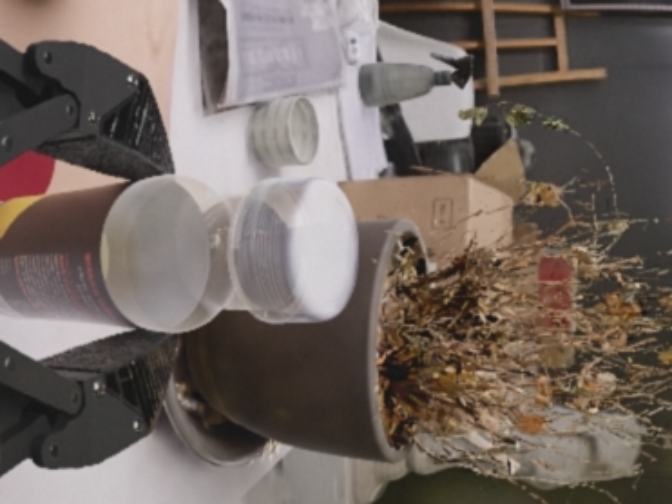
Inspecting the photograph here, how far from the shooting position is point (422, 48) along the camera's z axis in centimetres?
179.8

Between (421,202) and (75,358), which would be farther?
(421,202)

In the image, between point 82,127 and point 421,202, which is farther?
point 421,202

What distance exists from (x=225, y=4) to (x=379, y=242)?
286 mm

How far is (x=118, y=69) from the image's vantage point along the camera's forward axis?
13.5 cm

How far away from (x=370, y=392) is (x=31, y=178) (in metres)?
0.29

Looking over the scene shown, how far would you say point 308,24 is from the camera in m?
0.70

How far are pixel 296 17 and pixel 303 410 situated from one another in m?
0.51

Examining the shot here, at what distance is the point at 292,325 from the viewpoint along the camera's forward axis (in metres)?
0.40

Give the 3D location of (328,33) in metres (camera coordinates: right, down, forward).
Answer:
(-0.015, -0.341, 0.766)

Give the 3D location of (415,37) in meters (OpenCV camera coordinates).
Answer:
(0.283, -0.788, 1.782)

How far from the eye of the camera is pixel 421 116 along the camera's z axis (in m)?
1.80

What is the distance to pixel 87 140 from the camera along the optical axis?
127mm

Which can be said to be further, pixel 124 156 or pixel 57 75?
pixel 124 156

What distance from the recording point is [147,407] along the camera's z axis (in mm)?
150

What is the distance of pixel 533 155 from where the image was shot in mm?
1912

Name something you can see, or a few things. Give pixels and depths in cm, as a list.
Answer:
- labelled bottle [165, 269]: 14.9 cm
- printed papers [296, 35]: 65.4 cm
- small round ribbed container [296, 142]: 60.5 cm
- potted dried plant [336, 376]: 38.3 cm
- grey spray bottle [383, 78]: 90.2 cm

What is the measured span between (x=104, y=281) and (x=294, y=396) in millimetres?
271
